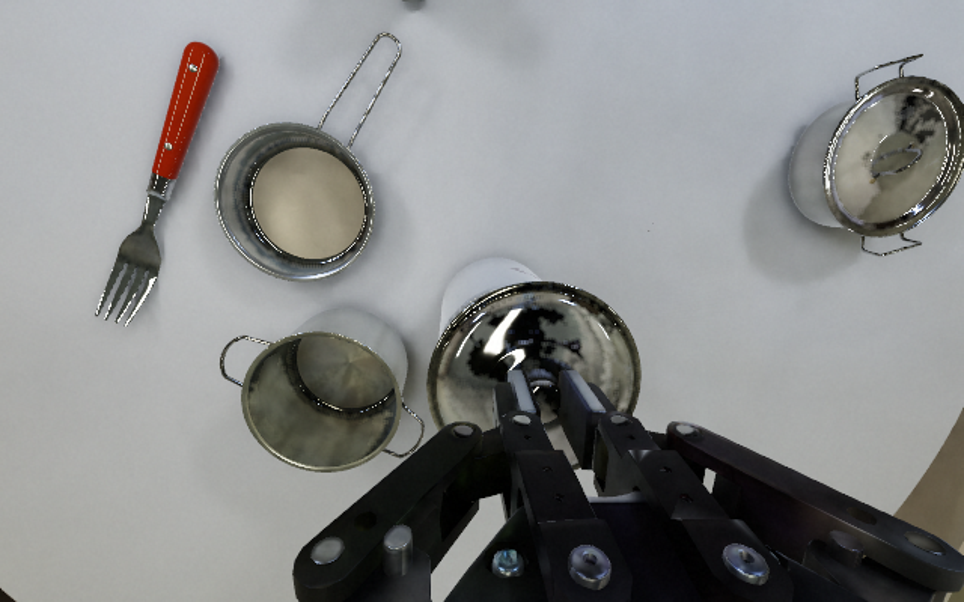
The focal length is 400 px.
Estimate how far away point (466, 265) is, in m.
0.30
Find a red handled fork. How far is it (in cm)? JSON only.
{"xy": [195, 54], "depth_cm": 24.3}
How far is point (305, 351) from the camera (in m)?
0.31
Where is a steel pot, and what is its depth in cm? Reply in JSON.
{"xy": [344, 377], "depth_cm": 31.5}
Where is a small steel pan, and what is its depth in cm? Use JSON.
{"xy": [280, 214], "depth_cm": 28.2}
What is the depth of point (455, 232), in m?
0.29
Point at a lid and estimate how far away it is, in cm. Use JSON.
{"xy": [875, 152], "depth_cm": 26.0}
